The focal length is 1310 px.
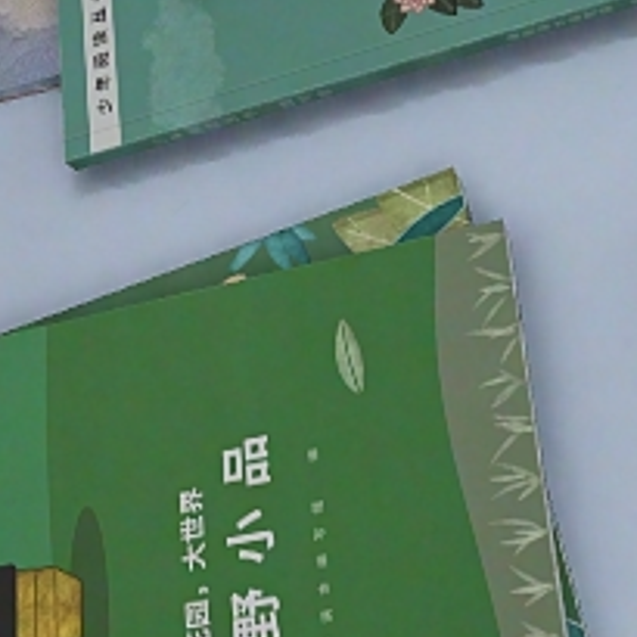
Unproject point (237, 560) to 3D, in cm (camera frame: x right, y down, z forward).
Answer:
(-2.1, 6.3, 34.6)

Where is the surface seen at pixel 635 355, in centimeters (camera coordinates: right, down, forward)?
(8.2, 1.0, 33.3)

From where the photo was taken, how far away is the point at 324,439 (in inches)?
13.66

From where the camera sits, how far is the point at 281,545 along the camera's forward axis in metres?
0.34

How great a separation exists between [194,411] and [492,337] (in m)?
0.09

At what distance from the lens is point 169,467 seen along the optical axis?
362 mm

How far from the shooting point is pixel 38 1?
44.5cm

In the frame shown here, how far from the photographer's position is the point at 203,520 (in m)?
0.35

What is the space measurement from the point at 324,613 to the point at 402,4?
17.4cm

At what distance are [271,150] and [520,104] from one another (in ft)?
0.25

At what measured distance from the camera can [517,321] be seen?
0.34 metres

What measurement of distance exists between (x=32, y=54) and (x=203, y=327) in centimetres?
12.7

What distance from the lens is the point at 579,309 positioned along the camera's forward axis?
343 mm

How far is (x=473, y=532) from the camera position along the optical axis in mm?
324

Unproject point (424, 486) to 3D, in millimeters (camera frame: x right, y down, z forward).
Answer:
(27, 43, 333)

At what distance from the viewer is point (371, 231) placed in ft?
1.20
